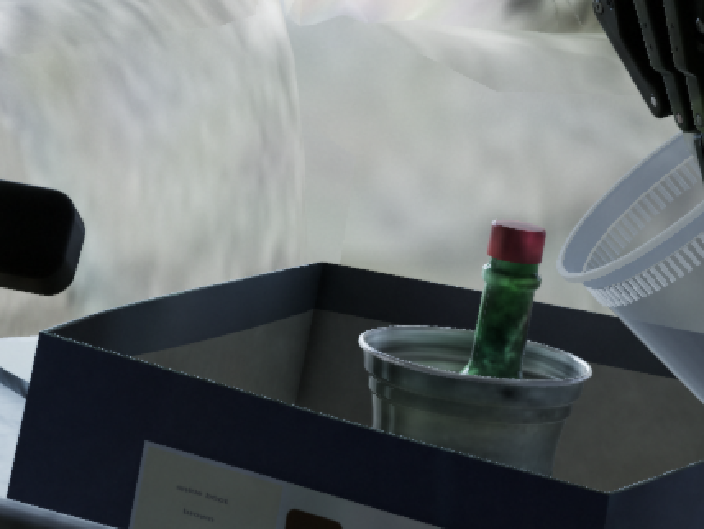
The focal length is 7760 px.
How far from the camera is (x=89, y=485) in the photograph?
126.72 inches

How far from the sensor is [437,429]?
3.27m

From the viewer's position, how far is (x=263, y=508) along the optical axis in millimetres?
3183

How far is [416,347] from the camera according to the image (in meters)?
3.34

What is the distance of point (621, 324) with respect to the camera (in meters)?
3.44

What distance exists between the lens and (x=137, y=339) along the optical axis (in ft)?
10.94

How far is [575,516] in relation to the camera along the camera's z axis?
3.12 m

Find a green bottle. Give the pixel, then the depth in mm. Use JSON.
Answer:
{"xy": [512, 299], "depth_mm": 3293}

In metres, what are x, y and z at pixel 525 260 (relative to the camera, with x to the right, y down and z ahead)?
(0.074, -0.002, 3.290)

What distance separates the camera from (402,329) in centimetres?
333.9
